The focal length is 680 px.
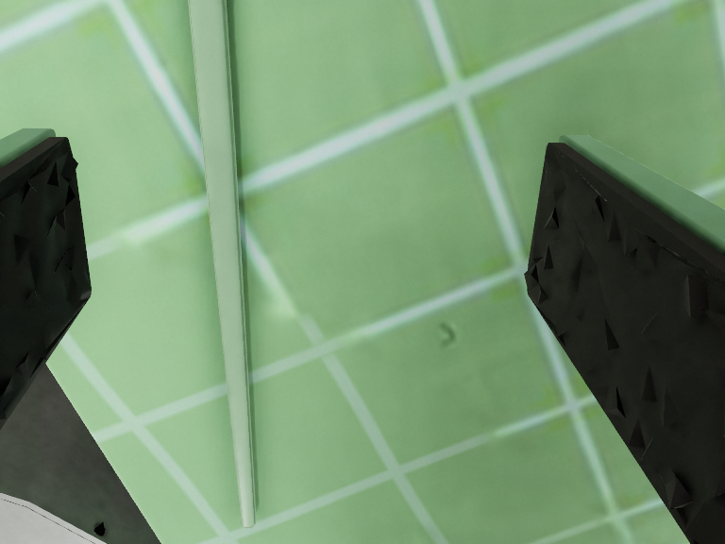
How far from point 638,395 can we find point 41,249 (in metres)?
0.06

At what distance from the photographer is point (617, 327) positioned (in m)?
0.07

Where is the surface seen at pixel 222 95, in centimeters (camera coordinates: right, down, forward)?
(-2.5, -3.1, 12.0)

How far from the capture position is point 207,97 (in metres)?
0.12

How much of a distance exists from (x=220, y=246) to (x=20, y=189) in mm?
63

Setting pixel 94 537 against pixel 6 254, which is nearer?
pixel 6 254

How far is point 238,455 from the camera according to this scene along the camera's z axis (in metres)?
0.16

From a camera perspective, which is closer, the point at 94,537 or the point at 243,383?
the point at 243,383

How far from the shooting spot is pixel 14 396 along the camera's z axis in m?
0.07

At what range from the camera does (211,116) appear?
0.12 metres

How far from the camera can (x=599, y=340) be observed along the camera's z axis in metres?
0.07

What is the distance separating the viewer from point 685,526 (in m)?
0.06

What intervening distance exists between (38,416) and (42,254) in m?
0.28

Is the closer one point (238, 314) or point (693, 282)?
point (693, 282)

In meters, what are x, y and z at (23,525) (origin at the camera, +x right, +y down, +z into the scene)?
(-0.142, 0.106, 0.283)

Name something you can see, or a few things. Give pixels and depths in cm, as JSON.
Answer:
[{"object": "green chopstick", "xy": [216, 75], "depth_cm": 11.8}]

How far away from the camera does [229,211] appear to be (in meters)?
0.13

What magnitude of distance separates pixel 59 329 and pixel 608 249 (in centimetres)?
6.3
